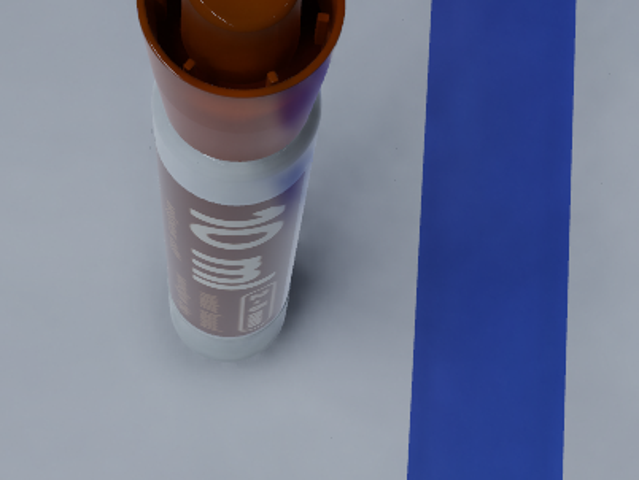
range to the surface at (587, 121) = 27 centimetres
the surface at (70, 132) z distance from camera = 26 centimetres
camera proximity the marker seen at (228, 301) vs the surface at (23, 420) = the marker seen at (228, 301)
the surface at (350, 323) depth from viewpoint = 26 centimetres
the surface at (375, 112) distance from viewpoint = 27 centimetres
the surface at (422, 228) distance to camera = 26 centimetres
